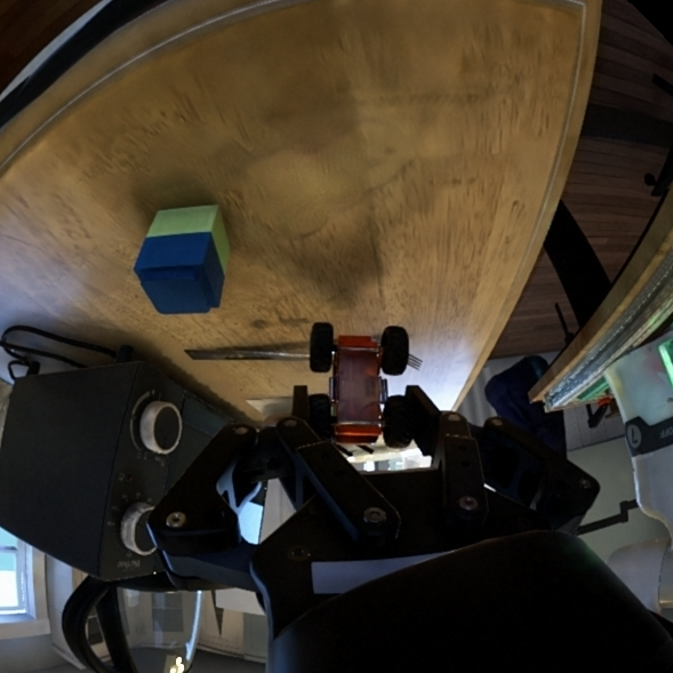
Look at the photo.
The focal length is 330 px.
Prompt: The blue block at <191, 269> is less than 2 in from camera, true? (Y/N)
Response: N

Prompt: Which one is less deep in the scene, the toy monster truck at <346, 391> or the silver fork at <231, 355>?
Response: the toy monster truck

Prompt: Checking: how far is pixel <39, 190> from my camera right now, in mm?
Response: about 104 mm

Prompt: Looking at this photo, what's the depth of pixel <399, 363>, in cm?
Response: about 17 cm

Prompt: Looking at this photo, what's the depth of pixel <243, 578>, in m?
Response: about 0.06 m

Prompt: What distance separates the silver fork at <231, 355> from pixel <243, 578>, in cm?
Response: about 22 cm

